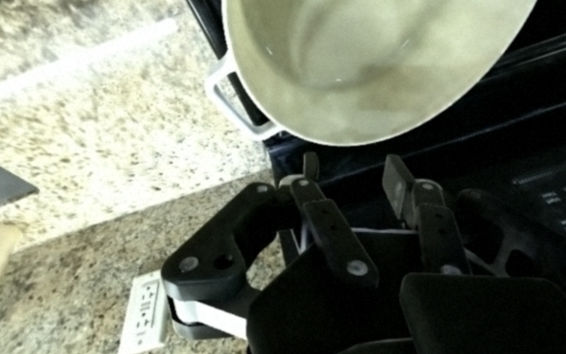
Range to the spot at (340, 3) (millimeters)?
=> 269 mm from the camera.
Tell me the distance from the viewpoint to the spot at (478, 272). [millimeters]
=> 82 mm or so.
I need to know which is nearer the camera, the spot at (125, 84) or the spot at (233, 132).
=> That would be the spot at (125, 84).
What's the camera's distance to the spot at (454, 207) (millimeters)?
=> The camera is 117 mm from the spot at (454, 207).
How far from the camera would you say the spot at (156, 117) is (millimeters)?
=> About 428 mm from the camera.
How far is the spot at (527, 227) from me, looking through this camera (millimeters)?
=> Somewhere near 95 mm.
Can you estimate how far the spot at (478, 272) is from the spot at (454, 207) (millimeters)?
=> About 41 mm.
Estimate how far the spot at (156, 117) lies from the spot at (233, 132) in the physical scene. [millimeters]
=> Roughly 117 mm.
